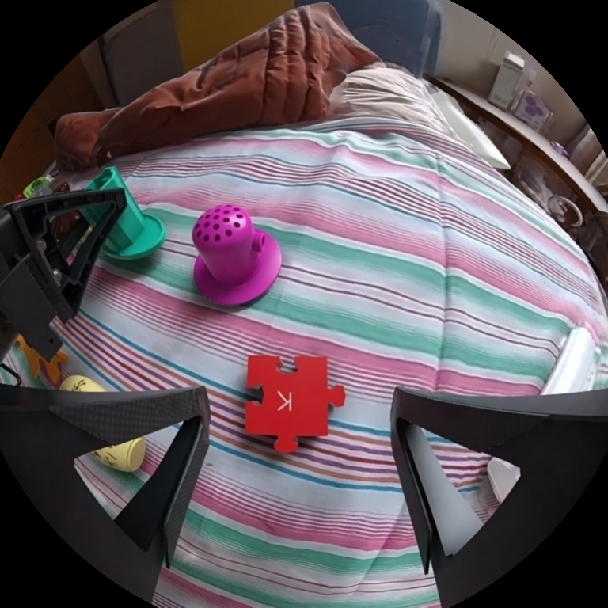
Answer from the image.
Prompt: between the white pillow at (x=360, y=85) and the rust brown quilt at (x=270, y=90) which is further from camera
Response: The white pillow.

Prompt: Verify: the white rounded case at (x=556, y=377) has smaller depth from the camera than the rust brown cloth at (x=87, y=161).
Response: Yes.

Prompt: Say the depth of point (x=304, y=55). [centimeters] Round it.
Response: 18 cm.

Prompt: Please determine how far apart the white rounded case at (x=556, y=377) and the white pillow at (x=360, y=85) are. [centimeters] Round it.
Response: 42 cm.

